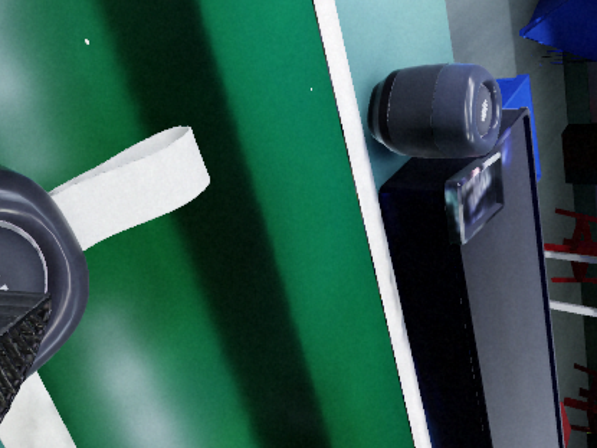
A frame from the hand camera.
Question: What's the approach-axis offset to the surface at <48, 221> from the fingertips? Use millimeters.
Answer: 74 mm.

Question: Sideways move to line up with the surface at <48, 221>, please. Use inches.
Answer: Left by 1.6 in.

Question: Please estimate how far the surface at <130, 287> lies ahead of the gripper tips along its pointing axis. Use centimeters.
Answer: 27.6 cm.

